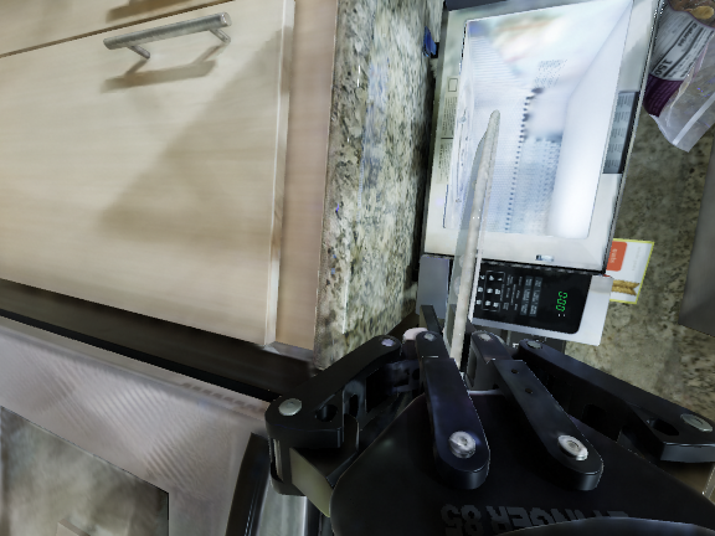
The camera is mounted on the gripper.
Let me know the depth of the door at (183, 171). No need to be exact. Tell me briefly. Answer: The camera is 0.39 meters from the door at (183, 171).
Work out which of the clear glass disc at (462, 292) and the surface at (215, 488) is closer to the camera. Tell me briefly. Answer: The clear glass disc at (462, 292) is in front.
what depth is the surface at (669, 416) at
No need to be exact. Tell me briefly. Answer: Roughly 0.07 meters from the viewpoint.
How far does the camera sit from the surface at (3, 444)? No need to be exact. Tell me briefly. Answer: 0.42 meters, roughly.
